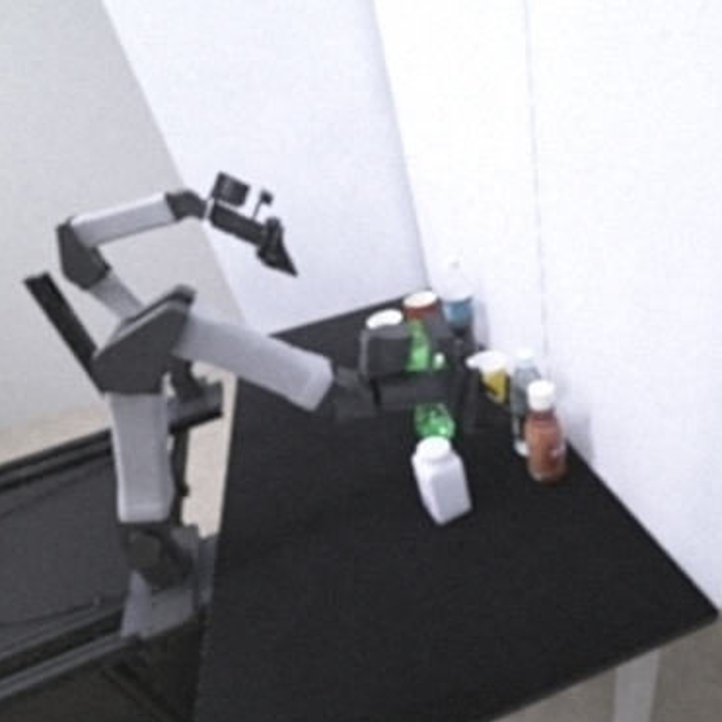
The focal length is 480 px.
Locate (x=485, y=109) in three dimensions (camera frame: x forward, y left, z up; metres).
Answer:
(0.765, -0.207, 0.386)

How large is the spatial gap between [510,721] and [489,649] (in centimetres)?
78.2

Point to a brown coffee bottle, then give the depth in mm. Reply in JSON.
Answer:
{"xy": [543, 421], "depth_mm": 662}

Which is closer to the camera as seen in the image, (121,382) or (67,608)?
(121,382)

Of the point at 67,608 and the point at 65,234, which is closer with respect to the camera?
the point at 67,608

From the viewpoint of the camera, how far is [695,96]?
35.3 centimetres

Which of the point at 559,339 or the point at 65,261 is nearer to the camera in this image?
the point at 559,339

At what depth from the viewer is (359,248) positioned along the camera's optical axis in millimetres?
1488

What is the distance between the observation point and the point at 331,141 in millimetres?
1363

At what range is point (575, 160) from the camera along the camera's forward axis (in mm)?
546

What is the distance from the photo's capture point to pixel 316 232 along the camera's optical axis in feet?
4.777

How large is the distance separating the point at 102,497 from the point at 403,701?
2.857ft

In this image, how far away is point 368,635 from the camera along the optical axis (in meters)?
0.586

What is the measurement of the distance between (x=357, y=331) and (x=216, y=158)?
548mm

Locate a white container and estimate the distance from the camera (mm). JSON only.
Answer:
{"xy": [448, 487], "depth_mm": 681}

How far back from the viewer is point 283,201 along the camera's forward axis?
1.412 m

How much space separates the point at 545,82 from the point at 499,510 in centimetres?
57.2

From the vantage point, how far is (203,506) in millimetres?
2124

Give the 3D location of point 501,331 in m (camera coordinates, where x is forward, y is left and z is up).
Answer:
(0.986, -0.308, 0.056)
